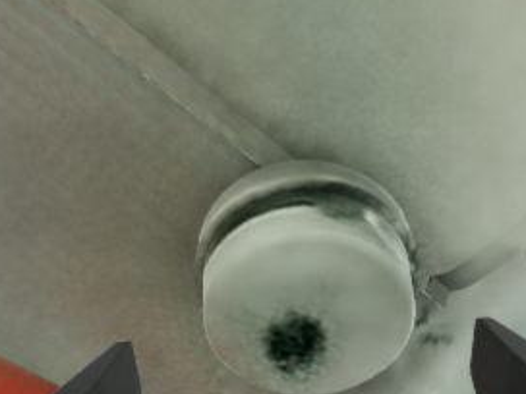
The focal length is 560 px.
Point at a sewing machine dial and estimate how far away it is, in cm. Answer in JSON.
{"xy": [343, 290], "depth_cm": 11.5}
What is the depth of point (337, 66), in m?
0.120
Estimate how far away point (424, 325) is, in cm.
15.4
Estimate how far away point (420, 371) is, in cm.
14.4
